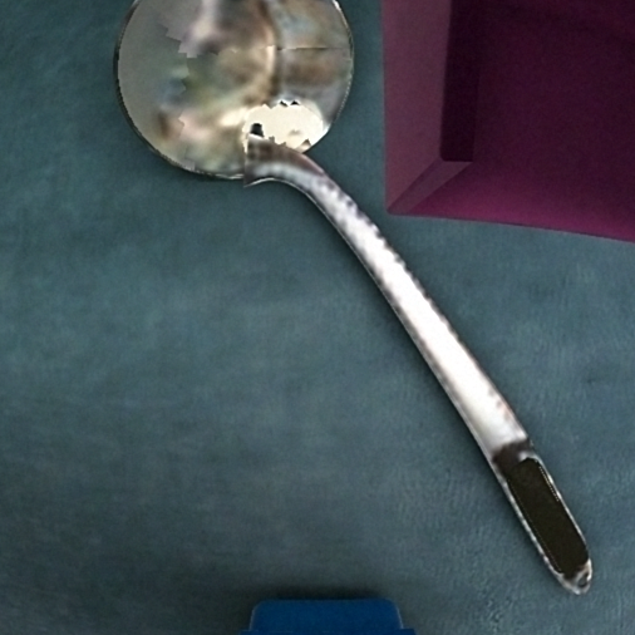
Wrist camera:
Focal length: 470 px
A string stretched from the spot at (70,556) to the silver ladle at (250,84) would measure 0.20 m.
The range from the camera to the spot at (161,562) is 0.16 m.
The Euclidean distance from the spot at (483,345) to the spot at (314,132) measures 0.10 m.
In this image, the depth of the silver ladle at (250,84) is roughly 0.15 m.
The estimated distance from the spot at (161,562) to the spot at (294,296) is 0.12 m.
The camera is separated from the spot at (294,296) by 0.16 m.
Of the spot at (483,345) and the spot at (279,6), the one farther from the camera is the spot at (483,345).
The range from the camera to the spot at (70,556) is 0.16 m.
